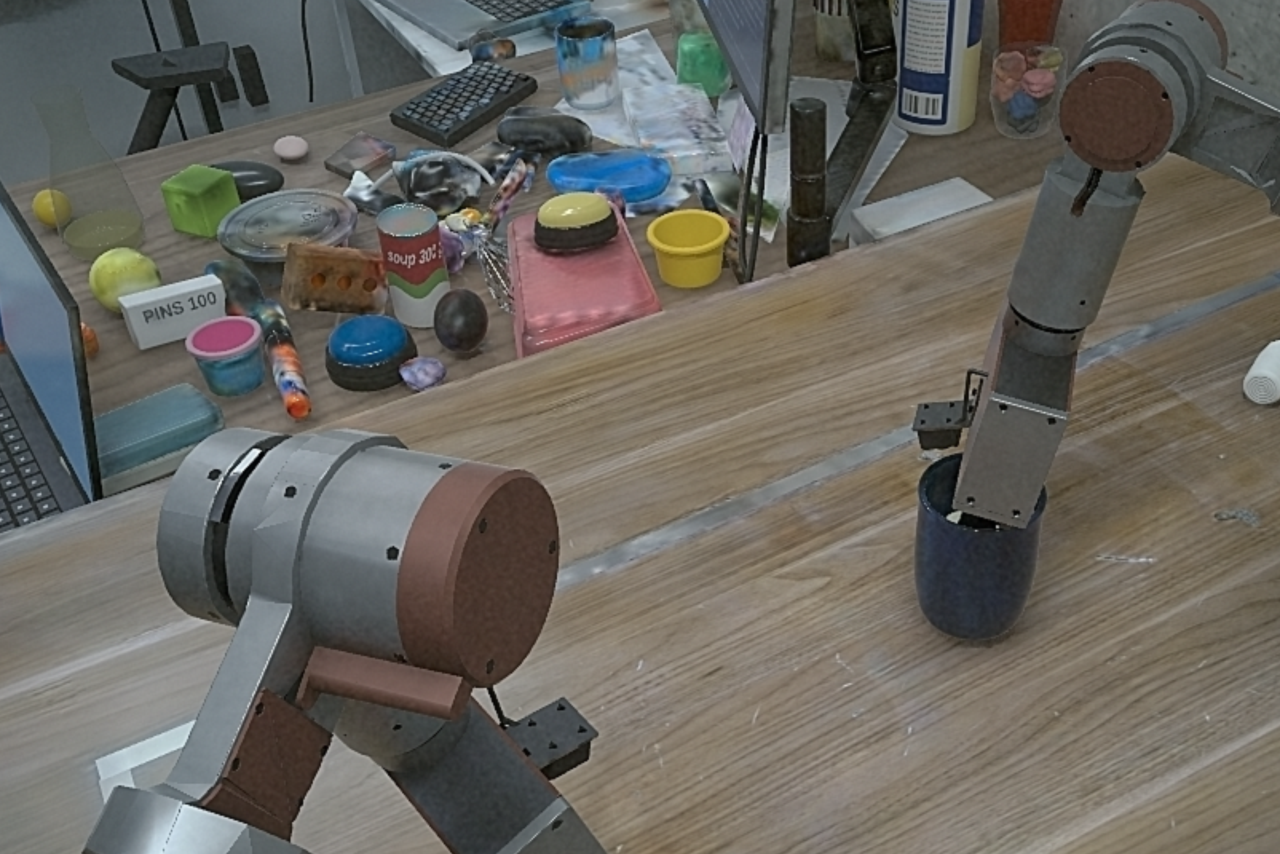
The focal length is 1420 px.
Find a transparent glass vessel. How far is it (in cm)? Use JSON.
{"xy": [107, 213], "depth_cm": 150.9}
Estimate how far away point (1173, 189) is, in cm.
141.4
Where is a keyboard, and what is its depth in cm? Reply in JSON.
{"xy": [433, 107], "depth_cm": 176.5}
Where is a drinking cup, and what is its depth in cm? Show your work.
Pixel: (583, 56)
Opposite edges: (583, 17), (591, 109)
Span in pixels = √((591 - 583)² + (109 - 17)²) = 92 px
True span ≈ 11.6 cm
Distance = focal length · true span / span in pixels = 1420 · 11.6 / 92 = 179.0 cm
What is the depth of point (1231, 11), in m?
1.530
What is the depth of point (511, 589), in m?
0.421
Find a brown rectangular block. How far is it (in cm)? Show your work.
Pixel: (318, 291)
Opposite edges: (333, 312), (339, 247)
Span in pixels = √((339 - 333)² + (312 - 247)²) = 65 px
True span ≈ 6.4 cm
Distance = focal length · true span / span in pixels = 1420 · 6.4 / 65 = 139.8 cm
